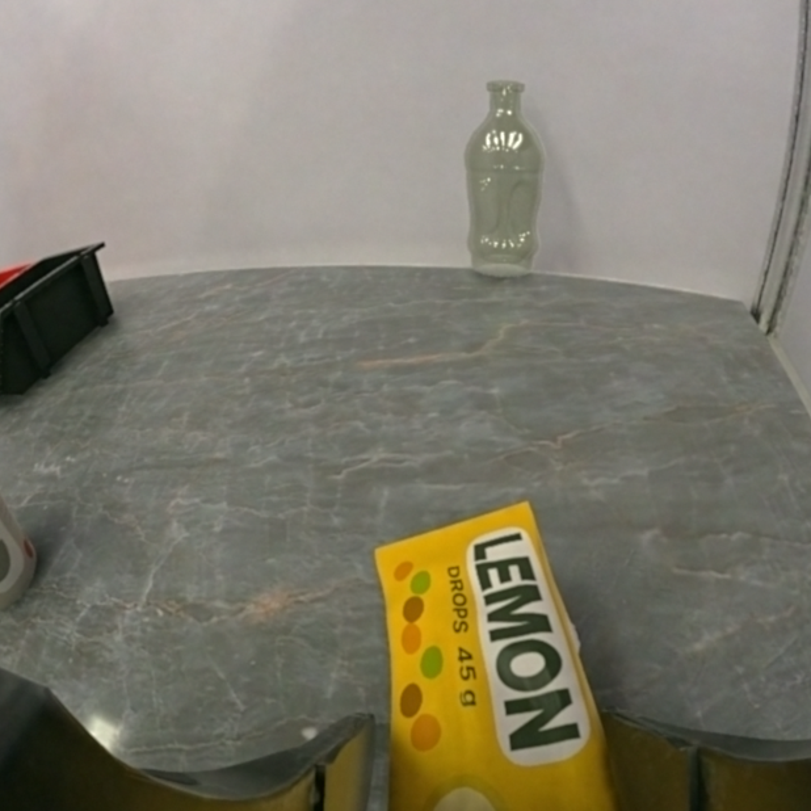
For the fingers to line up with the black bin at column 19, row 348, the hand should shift 38.0 centimetres to the left.
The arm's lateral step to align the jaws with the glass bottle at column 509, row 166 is 3.2 centimetres to the right.
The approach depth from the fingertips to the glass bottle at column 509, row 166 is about 29.3 centimetres.
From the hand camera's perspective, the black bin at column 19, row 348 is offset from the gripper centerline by 7.7 centimetres up.
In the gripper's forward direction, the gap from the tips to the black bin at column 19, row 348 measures 21.5 centimetres.
